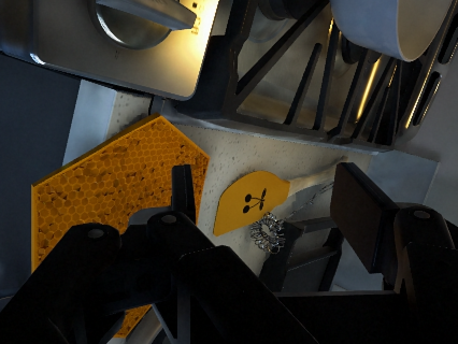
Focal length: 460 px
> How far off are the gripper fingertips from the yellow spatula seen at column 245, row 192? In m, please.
about 0.300 m
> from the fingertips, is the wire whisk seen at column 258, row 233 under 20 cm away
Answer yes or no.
no
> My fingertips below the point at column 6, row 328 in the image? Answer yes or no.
no
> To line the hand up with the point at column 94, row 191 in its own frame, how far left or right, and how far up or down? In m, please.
0.084 m left and 0.062 m down
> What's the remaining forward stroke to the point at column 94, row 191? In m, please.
about 0.126 m
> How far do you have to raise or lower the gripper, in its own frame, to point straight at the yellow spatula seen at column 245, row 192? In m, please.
0.133 m down
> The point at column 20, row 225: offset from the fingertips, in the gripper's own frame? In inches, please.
6.4 in left, 5.1 in down and 7.9 in forward
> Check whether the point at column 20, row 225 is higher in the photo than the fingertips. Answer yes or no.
no
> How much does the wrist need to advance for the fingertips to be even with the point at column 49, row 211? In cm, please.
about 11.0 cm
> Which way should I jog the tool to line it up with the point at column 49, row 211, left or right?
left
